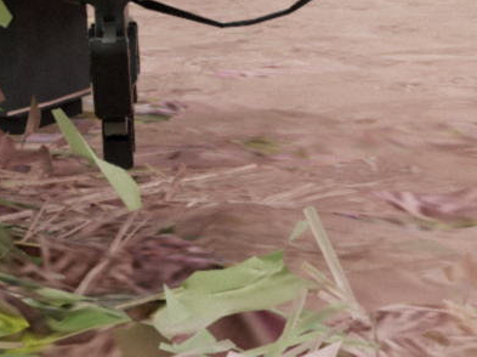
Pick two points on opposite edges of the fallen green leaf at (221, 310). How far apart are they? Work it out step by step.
Actual size ≈ 7.7 cm
Endpoints: (156, 328), (325, 283)
Size in pixels = √((325 − 156)² + (328 − 283)²) = 175 px
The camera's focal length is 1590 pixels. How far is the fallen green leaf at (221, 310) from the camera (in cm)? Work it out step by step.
Distance = focal length × actual size ÷ size in pixels = 1590 × 7.7 ÷ 175 = 70.0 cm
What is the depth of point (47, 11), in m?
1.451
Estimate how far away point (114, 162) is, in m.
1.173
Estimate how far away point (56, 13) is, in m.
1.465
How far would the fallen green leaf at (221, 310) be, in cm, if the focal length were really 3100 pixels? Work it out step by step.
Distance = focal length × actual size ÷ size in pixels = 3100 × 7.7 ÷ 175 = 136.4 cm
